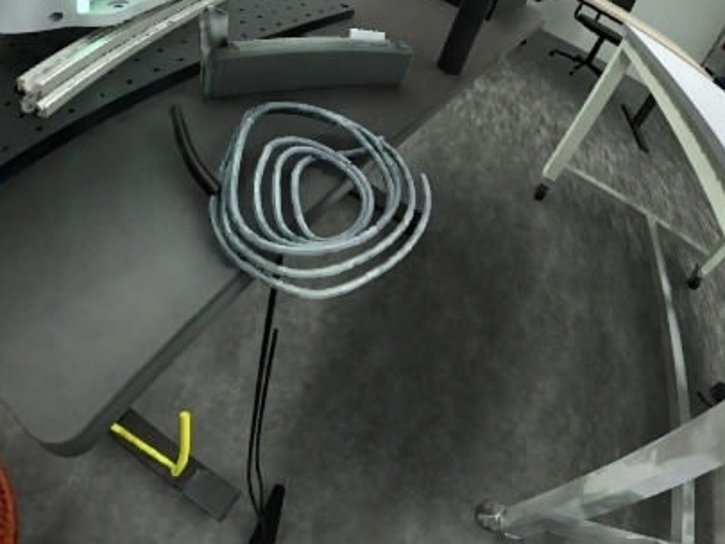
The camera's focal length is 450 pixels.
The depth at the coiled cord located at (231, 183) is 21.8 centimetres.
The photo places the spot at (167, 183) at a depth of 23.5 centimetres.
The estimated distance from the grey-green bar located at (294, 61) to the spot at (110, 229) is 18.1 centimetres.
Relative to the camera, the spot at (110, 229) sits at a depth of 20.5 centimetres.
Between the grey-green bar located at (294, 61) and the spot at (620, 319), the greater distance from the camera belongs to the spot at (620, 319).
